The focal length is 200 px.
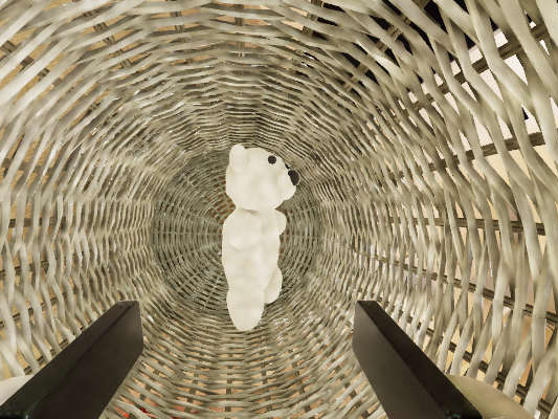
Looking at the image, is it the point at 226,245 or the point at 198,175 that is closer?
the point at 226,245

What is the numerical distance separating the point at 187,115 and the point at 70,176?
7.9cm

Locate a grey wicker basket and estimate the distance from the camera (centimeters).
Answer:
[344,202], 17.7 centimeters

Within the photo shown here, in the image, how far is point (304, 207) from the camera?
21.8cm

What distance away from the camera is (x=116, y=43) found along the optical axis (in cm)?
7.6

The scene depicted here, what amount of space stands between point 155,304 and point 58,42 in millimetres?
184

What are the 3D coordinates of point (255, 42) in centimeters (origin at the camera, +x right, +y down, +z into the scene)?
(-1.2, -7.8, 9.3)

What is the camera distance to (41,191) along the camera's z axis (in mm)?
90

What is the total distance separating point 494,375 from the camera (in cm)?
9.1

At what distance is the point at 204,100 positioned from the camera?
0.127 meters

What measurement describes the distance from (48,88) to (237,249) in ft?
0.848

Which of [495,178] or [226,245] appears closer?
[495,178]

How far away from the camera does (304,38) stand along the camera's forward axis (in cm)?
8.8

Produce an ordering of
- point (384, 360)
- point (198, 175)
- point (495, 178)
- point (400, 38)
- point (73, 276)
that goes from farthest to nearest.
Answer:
point (198, 175) > point (400, 38) > point (73, 276) > point (495, 178) > point (384, 360)

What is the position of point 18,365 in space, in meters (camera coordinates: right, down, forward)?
(-0.119, 0.071, 0.080)

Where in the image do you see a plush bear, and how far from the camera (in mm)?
(258, 274), 148 mm

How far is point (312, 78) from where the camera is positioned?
0.109 m

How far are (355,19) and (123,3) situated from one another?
0.085 metres

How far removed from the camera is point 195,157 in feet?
0.642
